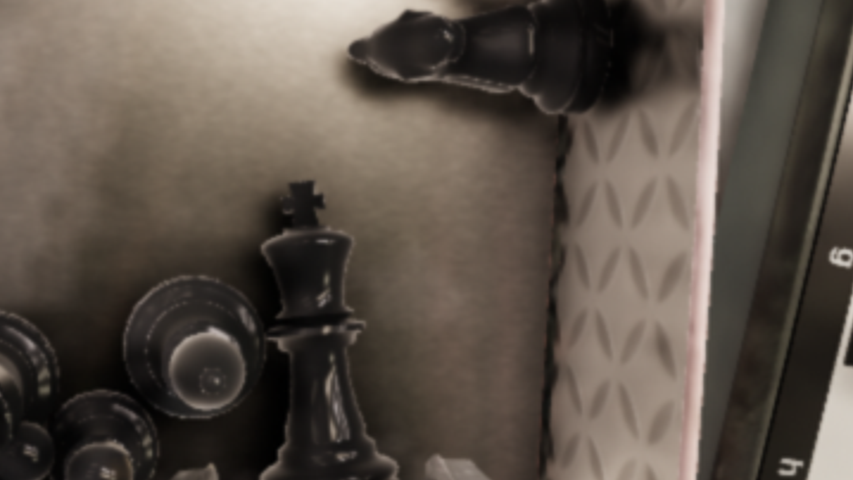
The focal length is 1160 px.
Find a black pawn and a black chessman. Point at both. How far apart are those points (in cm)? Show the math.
Black pawn: at (124, 462), depth ≈ 14.5 cm
Black chessman: at (578, 27), depth ≈ 15.2 cm
Offset in the image plane ≈ 8.2 cm
Depth offset = 15.2 − 14.5 = 0.7 cm
Straight-line distance = √(offset in the image plane² + depth offset²) = √(8.2² + 0.7²) = 8.2 cm
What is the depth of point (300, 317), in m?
0.16
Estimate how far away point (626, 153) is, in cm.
15.1
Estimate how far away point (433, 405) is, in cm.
17.4
